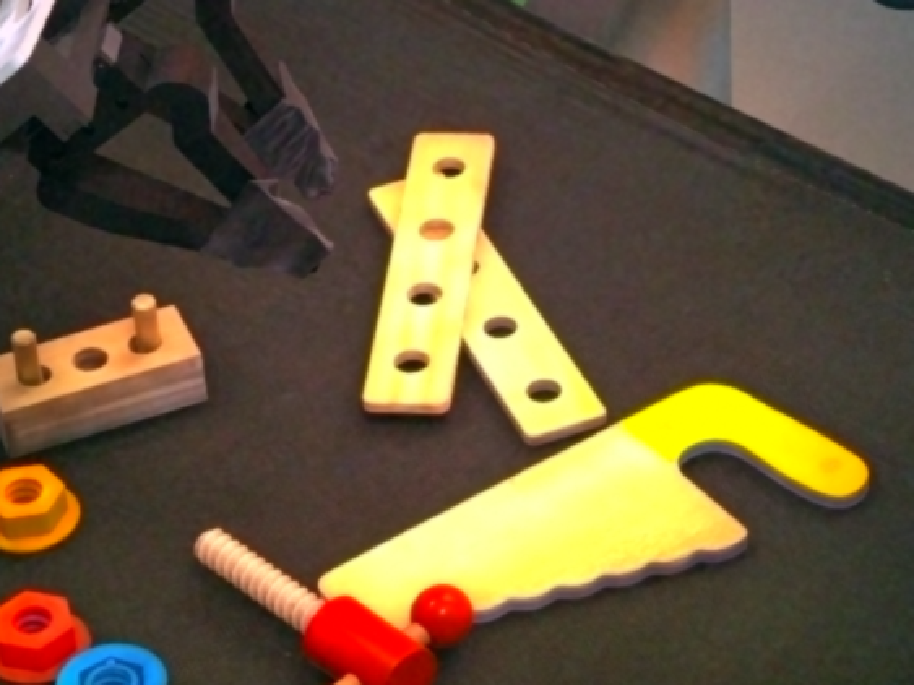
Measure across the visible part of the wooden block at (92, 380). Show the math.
Physical size ≈ 3.6 cm
Edge pixels: (79, 332), (107, 430)
Size in pixels = √((107 − 79)² + (430 − 332)²) = 102 px
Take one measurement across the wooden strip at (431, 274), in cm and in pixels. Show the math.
Physical size ≈ 3.0 cm
Edge pixels: (388, 266), (470, 281)
Size in pixels = √((470 − 388)² + (281 − 266)²) = 83 px
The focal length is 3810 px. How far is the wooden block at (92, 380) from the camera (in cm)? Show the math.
Distance from the camera = focal length × physical size / size in pixels = 3810 × 3.6 / 102 = 134.5 cm
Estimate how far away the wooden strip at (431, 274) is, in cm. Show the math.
Distance from the camera = focal length × physical size / size in pixels = 3810 × 3.0 / 83 = 137.7 cm
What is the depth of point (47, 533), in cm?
124.7
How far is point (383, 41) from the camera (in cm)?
145.1
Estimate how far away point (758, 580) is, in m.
1.206
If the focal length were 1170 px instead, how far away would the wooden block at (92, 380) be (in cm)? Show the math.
Distance from the camera = focal length × physical size / size in pixels = 1170 × 3.6 / 102 = 41.3 cm
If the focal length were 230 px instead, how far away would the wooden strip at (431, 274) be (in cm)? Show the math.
Distance from the camera = focal length × physical size / size in pixels = 230 × 3.0 / 83 = 8.3 cm
